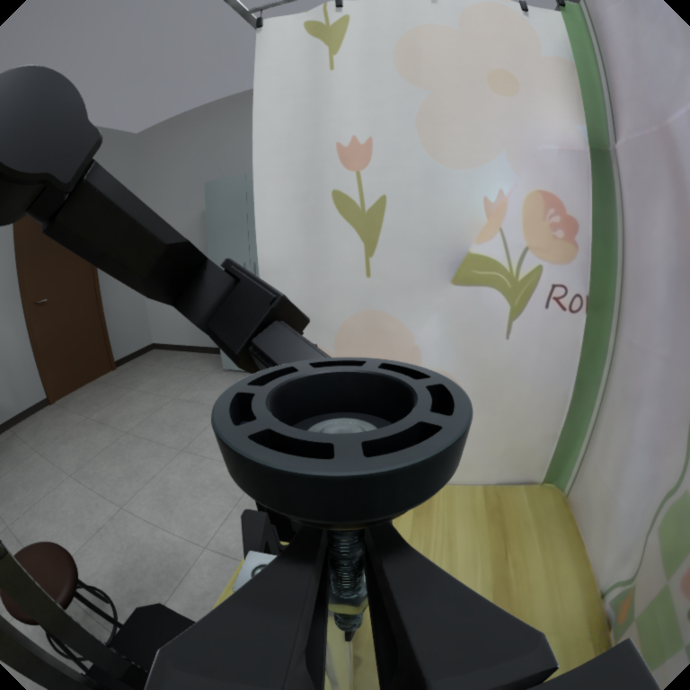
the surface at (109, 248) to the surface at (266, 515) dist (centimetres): 28.1
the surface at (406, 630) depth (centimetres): 3.5
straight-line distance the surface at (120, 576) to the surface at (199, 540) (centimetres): 43.1
